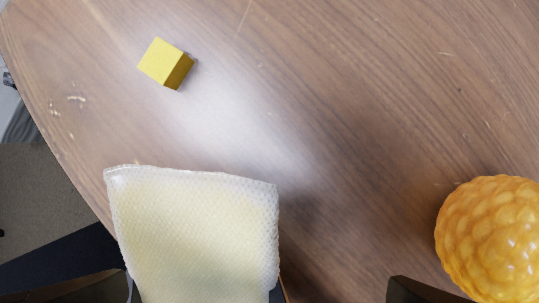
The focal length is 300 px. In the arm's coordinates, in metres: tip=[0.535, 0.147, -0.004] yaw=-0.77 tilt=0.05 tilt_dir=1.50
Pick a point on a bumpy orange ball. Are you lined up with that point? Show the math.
Bumpy orange ball: at (486, 222)
Where the gripper would land: (261, 260)
Offset right in the image ~ 0.117 m
Offset up in the image ~ 0.006 m
Image right, in the arm's axes = (cos(yaw), sin(yaw)) = (cos(-0.77), sin(-0.77)) = (0.718, -0.696)
Image up, in the arm's axes = (-sin(yaw), cos(yaw)) = (0.696, 0.718)
Move = offset right * image right + offset up * image up = 0.117 * (0.718, -0.696) + 0.006 * (0.696, 0.718) = (0.088, -0.077) m
Goal = tip + move = (0.535, 0.147) + (0.088, -0.077) = (0.623, 0.070) m
Length of the move = sqrt(0.088**2 + (-0.077)**2) = 0.117 m
Lined up (within 0.02 m)? 0.117 >= 0.02, so no
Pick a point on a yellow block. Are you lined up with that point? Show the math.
Yellow block: at (162, 70)
Where the gripper would land: (261, 260)
Offset right in the image ~ -0.068 m
Offset up in the image ~ 0.093 m
Image right, in the arm's axes = (cos(yaw), sin(yaw)) = (cos(-0.77), sin(-0.77)) = (0.718, -0.696)
Image up, in the arm's axes = (-sin(yaw), cos(yaw)) = (0.696, 0.718)
Move = offset right * image right + offset up * image up = -0.068 * (0.718, -0.696) + 0.093 * (0.696, 0.718) = (0.016, 0.114) m
Goal = tip + move = (0.535, 0.147) + (0.016, 0.114) = (0.551, 0.261) m
Length of the move = sqrt(0.016**2 + 0.114**2) = 0.115 m
Lined up (within 0.02 m)? 0.115 >= 0.02, so no
